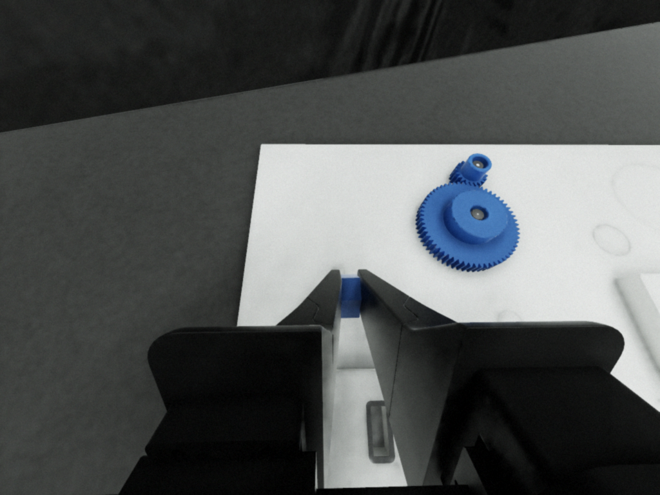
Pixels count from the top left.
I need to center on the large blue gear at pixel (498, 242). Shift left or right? right
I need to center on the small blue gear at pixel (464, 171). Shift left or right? right
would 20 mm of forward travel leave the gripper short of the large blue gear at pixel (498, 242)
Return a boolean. true
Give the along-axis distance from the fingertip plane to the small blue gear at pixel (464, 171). 0.069 m
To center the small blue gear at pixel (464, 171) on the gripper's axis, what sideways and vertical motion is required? right: 0.086 m, up: 0.045 m
